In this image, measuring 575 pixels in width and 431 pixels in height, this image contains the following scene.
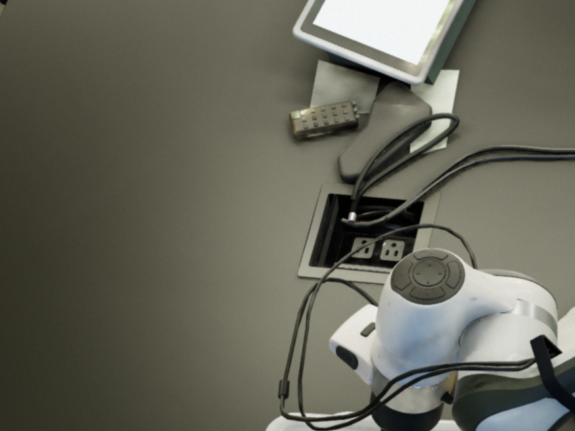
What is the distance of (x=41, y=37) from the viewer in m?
3.179

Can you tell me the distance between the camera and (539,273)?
2.800 metres

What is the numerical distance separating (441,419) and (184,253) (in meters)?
0.427

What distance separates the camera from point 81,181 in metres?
2.997

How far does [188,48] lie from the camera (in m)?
3.126

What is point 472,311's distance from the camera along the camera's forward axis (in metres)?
2.176

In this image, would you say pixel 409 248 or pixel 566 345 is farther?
pixel 409 248

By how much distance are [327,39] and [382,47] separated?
7.4cm

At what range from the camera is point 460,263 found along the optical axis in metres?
2.173

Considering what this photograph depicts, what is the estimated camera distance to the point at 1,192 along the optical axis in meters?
3.003

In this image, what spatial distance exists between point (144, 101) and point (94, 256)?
26.9cm

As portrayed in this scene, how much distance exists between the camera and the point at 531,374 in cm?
211.9

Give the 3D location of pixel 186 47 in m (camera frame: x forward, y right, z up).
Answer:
(3.128, -0.140, 0.233)

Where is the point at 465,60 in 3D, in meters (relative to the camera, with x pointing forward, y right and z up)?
(3.043, 0.241, 0.209)

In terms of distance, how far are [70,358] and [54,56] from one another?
52.7 cm

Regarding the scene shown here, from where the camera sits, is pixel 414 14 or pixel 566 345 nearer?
pixel 566 345

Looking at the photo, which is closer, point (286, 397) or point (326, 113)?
point (286, 397)

